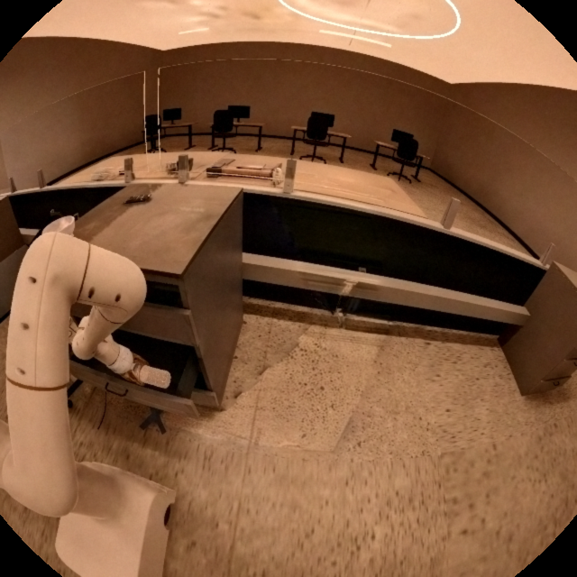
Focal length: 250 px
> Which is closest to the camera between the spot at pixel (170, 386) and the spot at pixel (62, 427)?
the spot at pixel (62, 427)
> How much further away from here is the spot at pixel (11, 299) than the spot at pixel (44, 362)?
roughly 371 mm
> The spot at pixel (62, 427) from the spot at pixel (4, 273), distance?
roughly 1222 mm
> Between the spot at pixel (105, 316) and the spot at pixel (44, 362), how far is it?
roughly 192 mm
